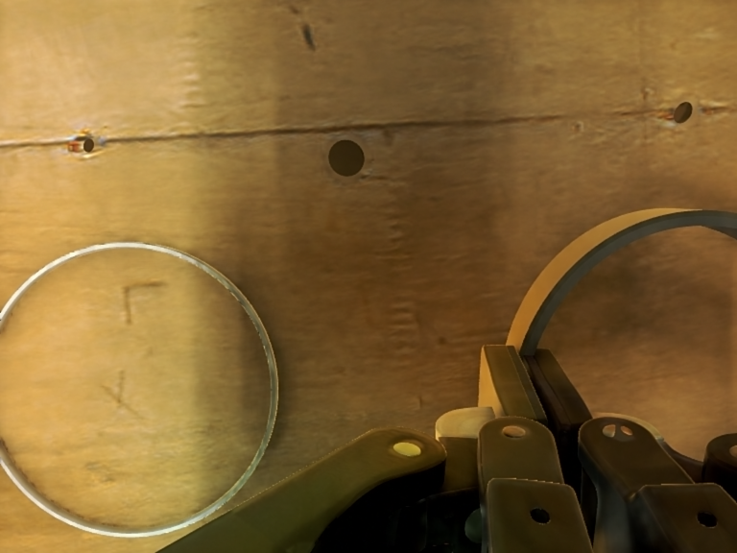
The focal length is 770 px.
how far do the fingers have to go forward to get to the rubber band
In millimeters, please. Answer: around 26 mm
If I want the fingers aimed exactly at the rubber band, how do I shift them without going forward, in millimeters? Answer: 130 mm left; 33 mm down
